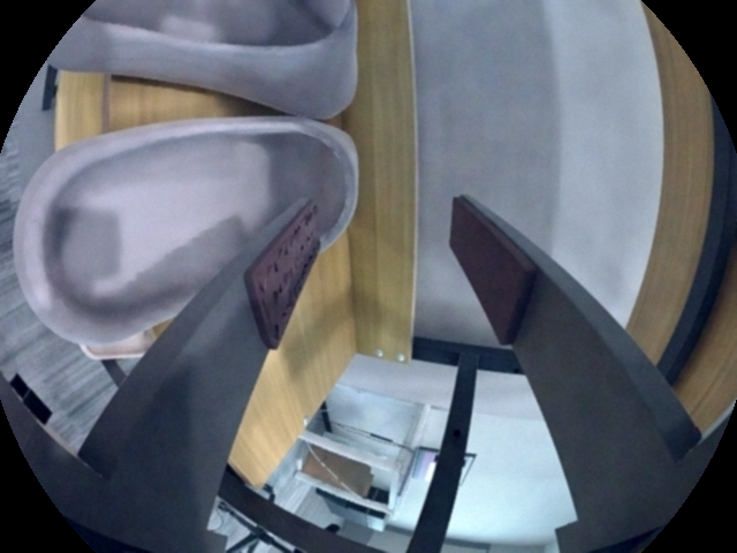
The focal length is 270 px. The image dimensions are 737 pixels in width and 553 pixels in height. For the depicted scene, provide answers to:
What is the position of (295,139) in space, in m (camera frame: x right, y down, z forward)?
(-0.052, -0.097, 0.169)

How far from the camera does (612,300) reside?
25.1cm

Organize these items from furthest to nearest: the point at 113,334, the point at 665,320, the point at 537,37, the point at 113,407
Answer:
the point at 537,37, the point at 665,320, the point at 113,334, the point at 113,407

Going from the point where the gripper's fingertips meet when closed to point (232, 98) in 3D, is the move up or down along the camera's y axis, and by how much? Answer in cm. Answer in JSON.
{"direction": "up", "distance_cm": 8.9}

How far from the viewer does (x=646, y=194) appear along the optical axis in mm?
186

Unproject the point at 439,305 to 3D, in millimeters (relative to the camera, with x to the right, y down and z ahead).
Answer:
(97, 40, 355)

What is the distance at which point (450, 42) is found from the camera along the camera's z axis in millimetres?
216

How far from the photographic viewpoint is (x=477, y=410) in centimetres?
40.1

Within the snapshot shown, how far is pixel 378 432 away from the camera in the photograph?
1.622 metres

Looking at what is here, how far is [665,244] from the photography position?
146 millimetres

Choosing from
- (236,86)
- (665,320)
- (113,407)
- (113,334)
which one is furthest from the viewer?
(665,320)

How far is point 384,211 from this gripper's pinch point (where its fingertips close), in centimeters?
19.0

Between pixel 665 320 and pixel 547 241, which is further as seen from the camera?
pixel 547 241

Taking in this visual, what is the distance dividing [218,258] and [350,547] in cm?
21.3

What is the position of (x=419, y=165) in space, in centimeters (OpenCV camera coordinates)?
(6.1, -13.2, 29.5)

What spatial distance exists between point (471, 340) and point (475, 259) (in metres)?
0.324

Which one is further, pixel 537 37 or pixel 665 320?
pixel 537 37

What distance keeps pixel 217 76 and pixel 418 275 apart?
311 mm

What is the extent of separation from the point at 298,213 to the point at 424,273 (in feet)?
0.940

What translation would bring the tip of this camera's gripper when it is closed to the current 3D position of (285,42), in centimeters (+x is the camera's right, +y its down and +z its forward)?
(-6.4, -14.2, 3.3)

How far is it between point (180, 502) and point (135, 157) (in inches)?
4.39

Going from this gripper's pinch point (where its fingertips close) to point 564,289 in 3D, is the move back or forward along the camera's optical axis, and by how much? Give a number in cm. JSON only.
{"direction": "back", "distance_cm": 6.0}

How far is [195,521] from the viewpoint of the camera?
0.020m

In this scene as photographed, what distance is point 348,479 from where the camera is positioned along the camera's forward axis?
1454 mm

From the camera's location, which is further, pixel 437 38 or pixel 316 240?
pixel 437 38

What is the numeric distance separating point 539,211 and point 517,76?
0.524 feet

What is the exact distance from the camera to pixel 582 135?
0.203m
